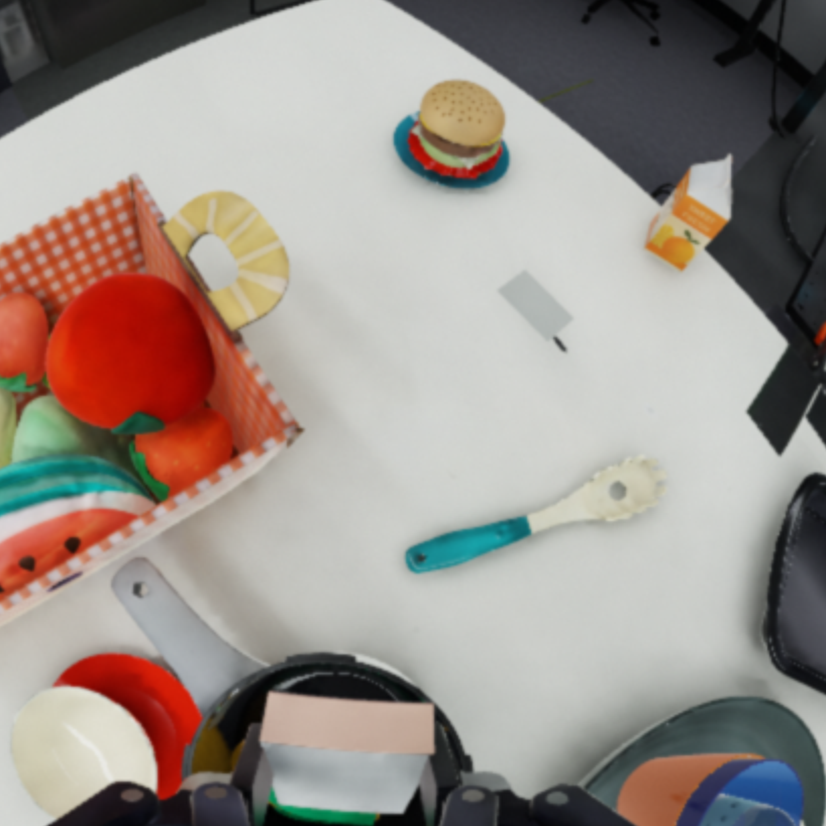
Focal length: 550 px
**sideways offset the red plush toy at 152,346 vs gripper
(Unit: millimetres)**
Left 86 millimetres.

**Still short of the plush strawberry at 9,342 after the jaws advance 48 millimetres straight ahead?**
Yes.

**Operator question: how far should I jog the arm left/right and up/down to center on the plush strawberry at 9,342? (Unit: millimetres)**
Left 178 millimetres and up 144 millimetres.

**My hand camera: how far up or down to the red plush toy at 152,346 from my aim? (Unit: millimetres)**
Up 137 millimetres.

**I want to know how far the red plush toy at 152,346 is from the camera. (Unit: millimetres)**
Around 230 millimetres.

